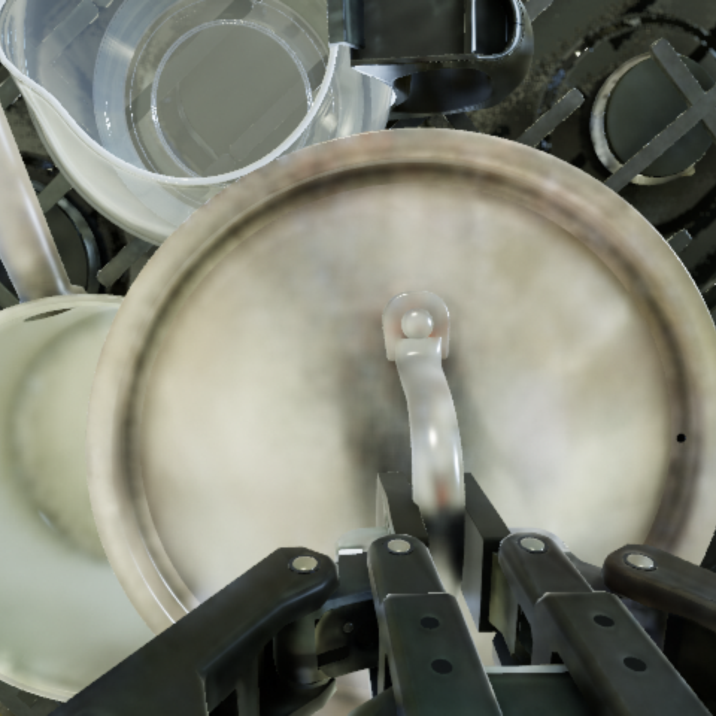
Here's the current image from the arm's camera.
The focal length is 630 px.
Is the tool tip left of the stove grate near [709, 117]? True or false?
Answer:
True
Quick check: fingertips to the stove grate near [709, 117], along the approach axis, how far? In cm, please.
Answer:
20.5
To have my jaws aim straight at the stove grate near [709, 117], which way in my camera view: up or down?
Answer:
up
